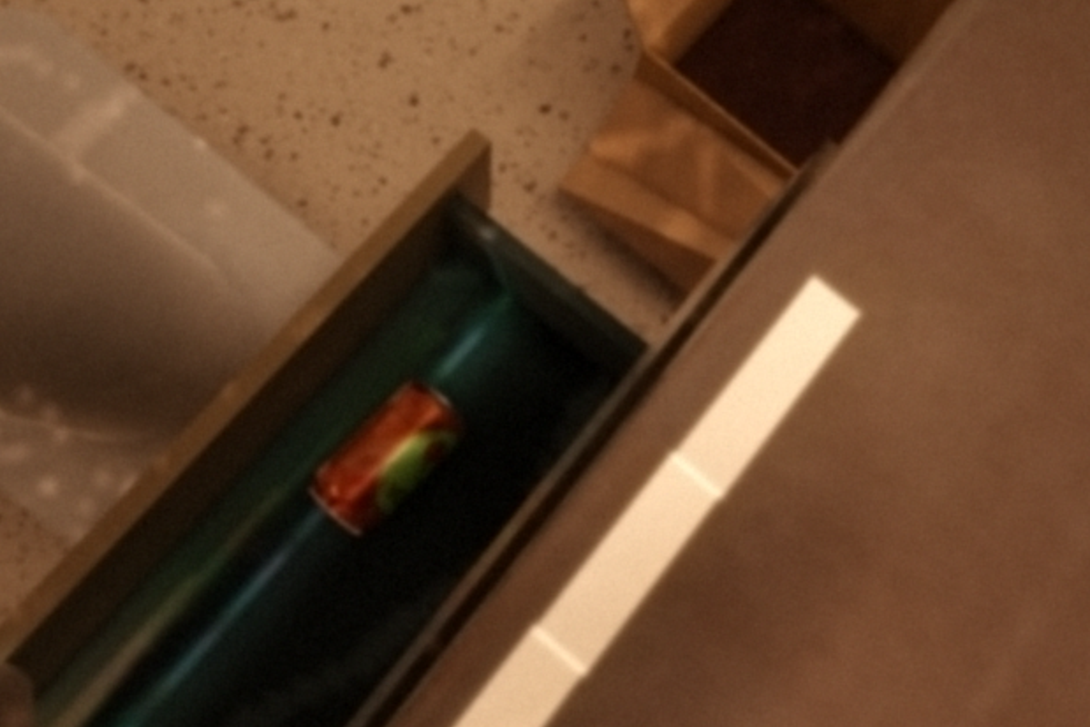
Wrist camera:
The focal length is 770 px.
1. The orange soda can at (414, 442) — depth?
60.0 cm.
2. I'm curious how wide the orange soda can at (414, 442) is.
About 6.4 cm across.
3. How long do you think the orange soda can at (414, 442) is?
Best guess, 12.2 cm.
